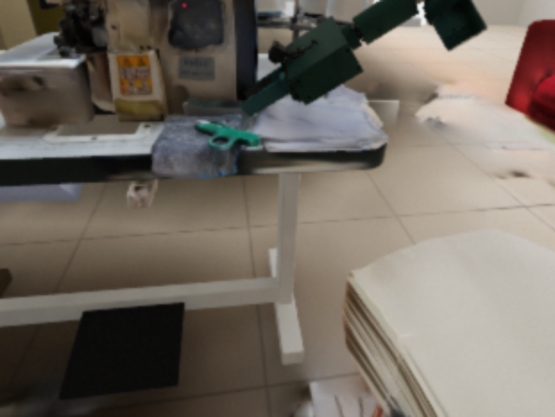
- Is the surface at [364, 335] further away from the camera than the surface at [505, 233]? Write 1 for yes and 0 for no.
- 0
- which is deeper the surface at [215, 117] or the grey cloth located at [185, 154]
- The surface at [215, 117]
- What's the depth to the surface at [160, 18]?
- Around 486 mm
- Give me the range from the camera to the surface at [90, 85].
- Around 508 mm
